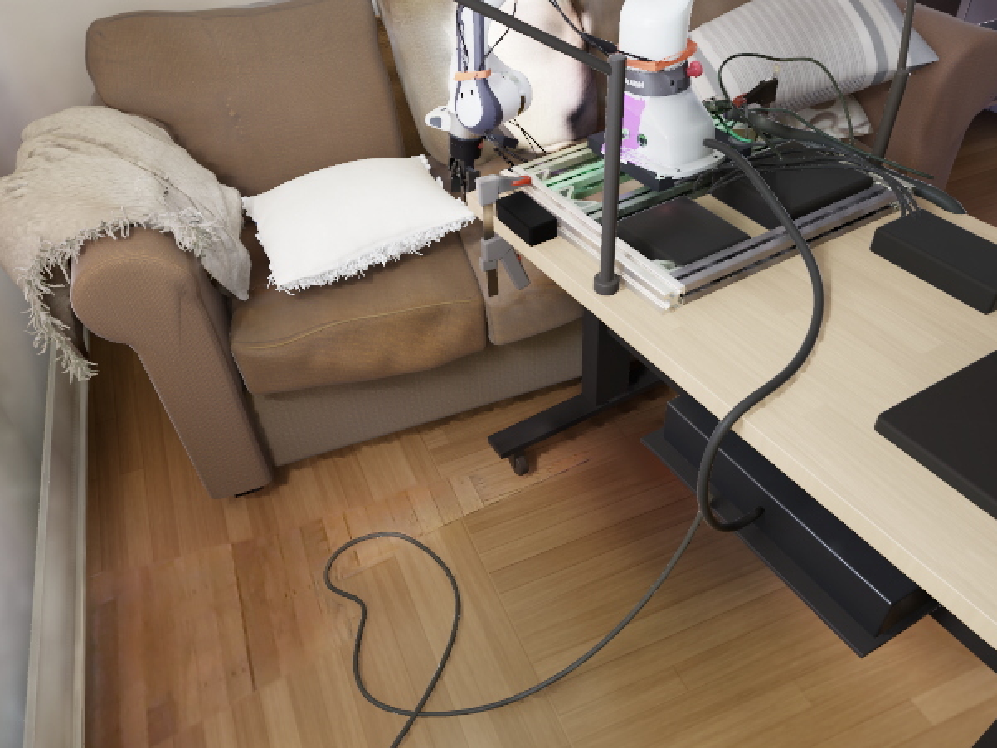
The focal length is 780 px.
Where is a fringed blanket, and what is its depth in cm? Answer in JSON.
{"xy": [100, 189], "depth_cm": 150.8}
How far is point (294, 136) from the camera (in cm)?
189.7
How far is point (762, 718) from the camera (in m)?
1.426
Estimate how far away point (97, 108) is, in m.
1.722
